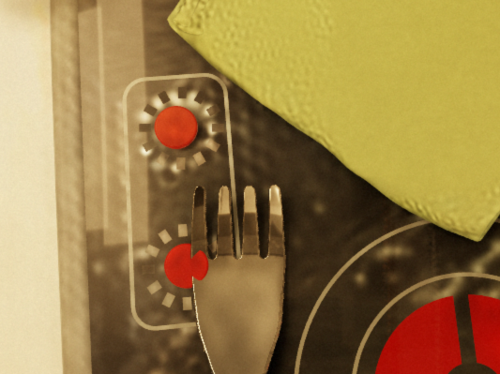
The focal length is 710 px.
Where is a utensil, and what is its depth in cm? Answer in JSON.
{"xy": [234, 332], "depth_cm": 17.9}
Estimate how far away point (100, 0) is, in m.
0.200
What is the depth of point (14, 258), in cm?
19.1
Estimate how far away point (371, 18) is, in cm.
19.0
